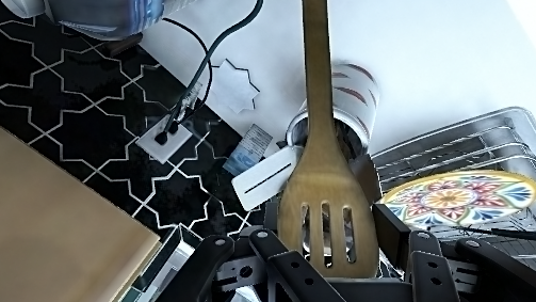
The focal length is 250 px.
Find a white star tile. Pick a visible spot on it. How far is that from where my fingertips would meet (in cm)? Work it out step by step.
Where the fingertips would meet: pixel (324, 214), depth ≈ 16.7 cm
White star tile: pixel (231, 93), depth ≈ 64.5 cm
Ahead = object depth − fingertip depth = 64.5 − 16.7 = 47.8 cm
Right of the fingertips ≈ -15.2 cm
Down from the fingertips ≈ -20.3 cm
Distance = √(ahead² + right² + down²) = √(47.8² + (-15.2)² + (-20.3)²) = 54.1 cm
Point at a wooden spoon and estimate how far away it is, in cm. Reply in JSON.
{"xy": [329, 165], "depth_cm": 17.3}
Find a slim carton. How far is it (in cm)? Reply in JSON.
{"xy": [248, 145], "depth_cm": 65.1}
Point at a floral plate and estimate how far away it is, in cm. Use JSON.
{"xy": [461, 193], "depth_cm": 49.1}
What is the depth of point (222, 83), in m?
0.636
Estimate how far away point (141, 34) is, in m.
0.627
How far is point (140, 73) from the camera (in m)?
0.634
